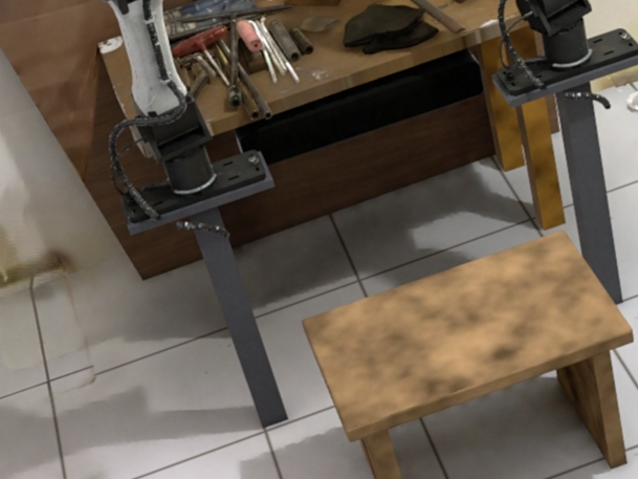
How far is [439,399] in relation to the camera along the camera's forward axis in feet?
6.717

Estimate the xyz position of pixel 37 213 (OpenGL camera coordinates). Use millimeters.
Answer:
(-500, 46, -2835)

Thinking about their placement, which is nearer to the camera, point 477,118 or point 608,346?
point 608,346

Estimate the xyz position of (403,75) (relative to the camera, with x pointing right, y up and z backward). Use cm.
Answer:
(12.9, 24.9, -241.9)

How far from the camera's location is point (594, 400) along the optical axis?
2.181m

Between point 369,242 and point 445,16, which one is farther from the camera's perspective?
point 369,242

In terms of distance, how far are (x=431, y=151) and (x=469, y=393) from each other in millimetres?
896

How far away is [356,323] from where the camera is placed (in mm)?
2203

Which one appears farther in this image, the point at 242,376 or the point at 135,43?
the point at 242,376

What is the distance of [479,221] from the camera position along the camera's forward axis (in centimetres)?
275.9

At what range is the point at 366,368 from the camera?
6.966 feet

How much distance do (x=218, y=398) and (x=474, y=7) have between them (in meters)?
0.739

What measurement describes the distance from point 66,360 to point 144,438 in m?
0.279

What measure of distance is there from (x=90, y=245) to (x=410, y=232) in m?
0.586

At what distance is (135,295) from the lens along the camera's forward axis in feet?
9.245

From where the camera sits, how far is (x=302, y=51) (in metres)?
2.466

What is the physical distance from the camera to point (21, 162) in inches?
109.28
